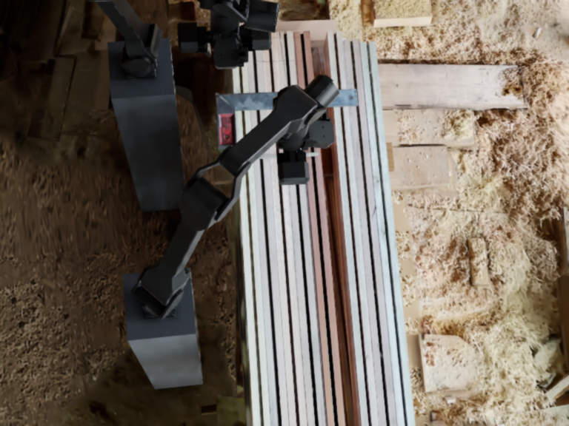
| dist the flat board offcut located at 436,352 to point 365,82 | 0.64 m |
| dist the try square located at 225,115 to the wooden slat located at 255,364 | 0.55 m |
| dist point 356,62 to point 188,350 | 0.76 m |
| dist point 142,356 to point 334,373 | 0.48 m |
